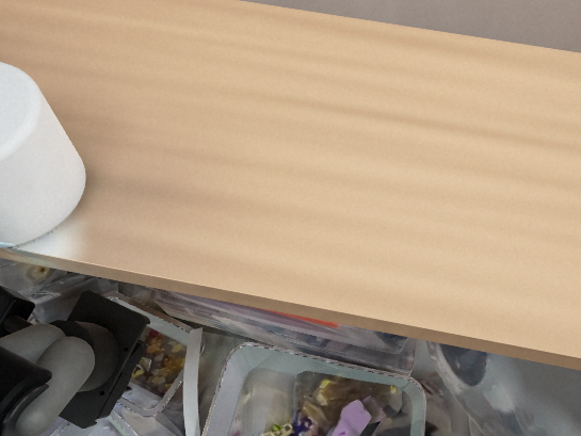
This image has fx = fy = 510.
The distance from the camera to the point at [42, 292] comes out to sixty centimetres.
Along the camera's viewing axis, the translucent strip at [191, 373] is fifty centimetres out.
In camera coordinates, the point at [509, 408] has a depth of forty-five centimetres.
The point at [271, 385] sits fifty-five centimetres from the camera.
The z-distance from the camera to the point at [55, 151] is twenty-five centimetres.
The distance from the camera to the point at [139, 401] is fifty-five centimetres.
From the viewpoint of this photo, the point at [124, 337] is forty-six centimetres away.
